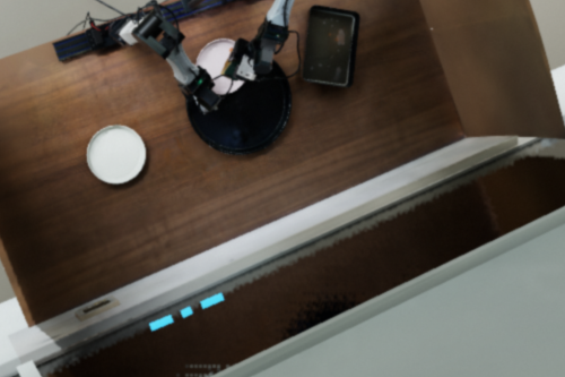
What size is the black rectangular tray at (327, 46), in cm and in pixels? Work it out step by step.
Real size ≈ 26.6 cm
Edge pixels: (326, 84), (334, 8)
Apparent size = sqrt((334 - 326)^2 + (84 - 8)^2) = 76 px
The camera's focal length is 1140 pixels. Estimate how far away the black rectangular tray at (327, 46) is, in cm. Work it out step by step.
Distance = focal length * real size / apparent size = 1140 * 26.6 / 76 = 399.0 cm
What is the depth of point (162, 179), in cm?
369.3
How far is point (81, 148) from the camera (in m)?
3.601
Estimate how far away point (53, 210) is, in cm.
355.8
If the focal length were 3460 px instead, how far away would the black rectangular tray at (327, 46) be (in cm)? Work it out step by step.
Distance = focal length * real size / apparent size = 3460 * 26.6 / 76 = 1211.0 cm
